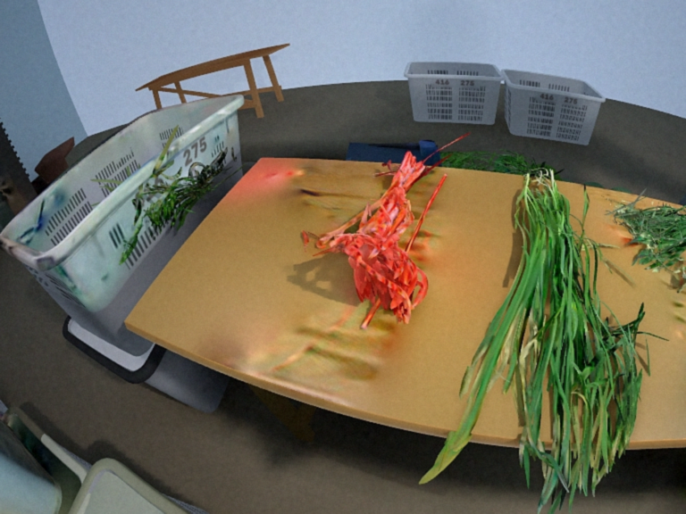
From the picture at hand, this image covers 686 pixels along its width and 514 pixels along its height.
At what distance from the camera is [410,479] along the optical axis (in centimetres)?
69.6

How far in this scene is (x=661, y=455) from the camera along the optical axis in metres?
0.524

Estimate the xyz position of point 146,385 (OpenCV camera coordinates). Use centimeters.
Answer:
(-68.9, 45.0, 98.1)

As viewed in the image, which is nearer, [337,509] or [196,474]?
[337,509]

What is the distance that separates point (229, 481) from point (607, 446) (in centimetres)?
88.3

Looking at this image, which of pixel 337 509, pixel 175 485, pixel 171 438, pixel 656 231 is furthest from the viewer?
pixel 171 438

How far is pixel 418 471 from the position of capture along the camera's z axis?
0.708 metres

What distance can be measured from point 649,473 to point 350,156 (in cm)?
135.8

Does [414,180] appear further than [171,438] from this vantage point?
No

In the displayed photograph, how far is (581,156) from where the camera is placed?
1.655 m

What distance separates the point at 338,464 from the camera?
29.61 inches

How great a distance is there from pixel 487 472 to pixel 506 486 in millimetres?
66

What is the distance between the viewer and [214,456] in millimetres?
791

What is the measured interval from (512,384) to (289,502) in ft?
2.333

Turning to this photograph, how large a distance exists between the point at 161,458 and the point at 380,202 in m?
0.973

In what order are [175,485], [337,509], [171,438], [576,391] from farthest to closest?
[171,438] → [175,485] → [337,509] → [576,391]

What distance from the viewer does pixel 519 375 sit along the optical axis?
11.22 inches

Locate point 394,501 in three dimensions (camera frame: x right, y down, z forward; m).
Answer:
(0.125, 0.596, 0.662)

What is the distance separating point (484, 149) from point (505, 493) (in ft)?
5.780

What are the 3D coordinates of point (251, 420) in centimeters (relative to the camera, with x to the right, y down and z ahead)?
(-26.5, 47.5, 86.8)

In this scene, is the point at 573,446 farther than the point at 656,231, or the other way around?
the point at 656,231

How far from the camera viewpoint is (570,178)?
1.502 meters

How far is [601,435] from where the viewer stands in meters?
0.213
